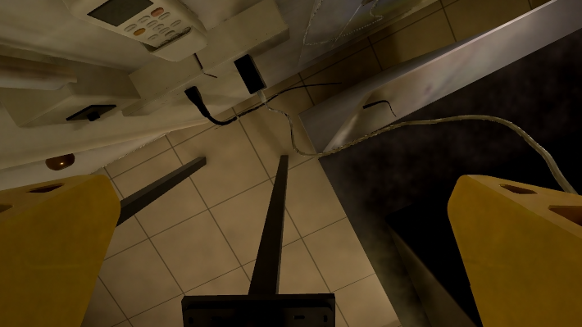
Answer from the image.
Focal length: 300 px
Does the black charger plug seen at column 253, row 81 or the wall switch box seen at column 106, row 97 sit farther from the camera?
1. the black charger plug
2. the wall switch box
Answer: 1
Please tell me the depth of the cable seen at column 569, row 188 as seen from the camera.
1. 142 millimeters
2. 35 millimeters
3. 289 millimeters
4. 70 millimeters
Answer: 1
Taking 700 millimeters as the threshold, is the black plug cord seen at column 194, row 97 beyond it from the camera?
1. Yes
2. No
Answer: 2
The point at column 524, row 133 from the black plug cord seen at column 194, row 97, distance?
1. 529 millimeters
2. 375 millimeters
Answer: 2
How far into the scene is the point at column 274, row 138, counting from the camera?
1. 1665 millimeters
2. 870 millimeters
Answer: 1
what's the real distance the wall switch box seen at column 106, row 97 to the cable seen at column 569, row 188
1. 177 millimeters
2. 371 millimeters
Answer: 2
